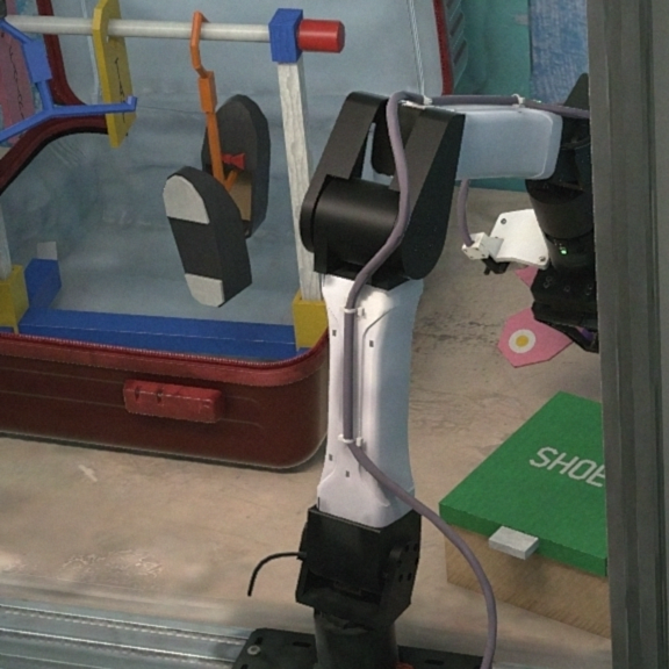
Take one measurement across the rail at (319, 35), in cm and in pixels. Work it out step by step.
Physical span ≈ 4.1 cm
Edges: (296, 35), (344, 37)
Span in the image = √((344 − 296)² + (37 − 35)²) = 48 px
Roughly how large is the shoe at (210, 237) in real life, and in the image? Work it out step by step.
Physical span ≈ 12.6 cm
Edges: (189, 166), (229, 300)
Span in the image = √((229 − 189)² + (300 − 166)²) = 140 px
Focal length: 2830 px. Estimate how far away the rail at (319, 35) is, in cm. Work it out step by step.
Depth = focal length × physical span / span in the image = 2830 × 4.1 / 48 = 241.7 cm
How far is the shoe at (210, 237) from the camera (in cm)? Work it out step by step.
Depth = focal length × physical span / span in the image = 2830 × 12.6 / 140 = 254.7 cm
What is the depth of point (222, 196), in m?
2.427
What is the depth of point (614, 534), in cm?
170.1
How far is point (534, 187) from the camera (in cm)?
230.9
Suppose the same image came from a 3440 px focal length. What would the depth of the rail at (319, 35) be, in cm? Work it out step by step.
Depth = focal length × physical span / span in the image = 3440 × 4.1 / 48 = 293.8 cm
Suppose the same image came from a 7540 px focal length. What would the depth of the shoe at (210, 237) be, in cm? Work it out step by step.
Depth = focal length × physical span / span in the image = 7540 × 12.6 / 140 = 678.6 cm
